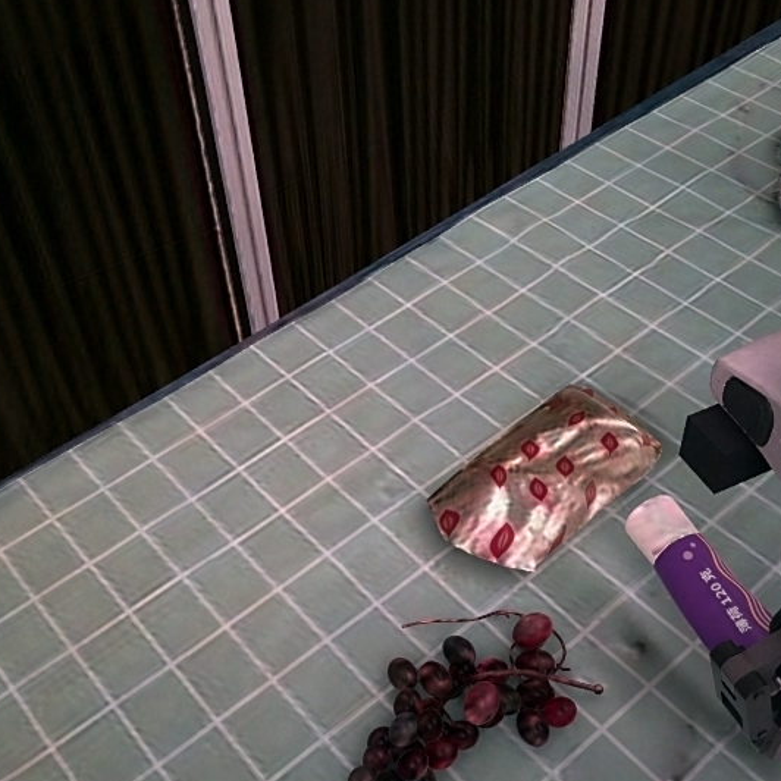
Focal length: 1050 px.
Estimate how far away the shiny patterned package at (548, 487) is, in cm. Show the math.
Physical size ≈ 8.2 cm
Opposite edges: (502, 433), (582, 526)
Apparent size = √((582 − 502)² + (526 − 433)²) = 123 px
Distance = focal length × physical size / apparent size = 1050 × 8.2 / 123 = 70.0 cm
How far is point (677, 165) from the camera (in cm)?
93.6
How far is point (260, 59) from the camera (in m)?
1.091
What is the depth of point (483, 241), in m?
0.882
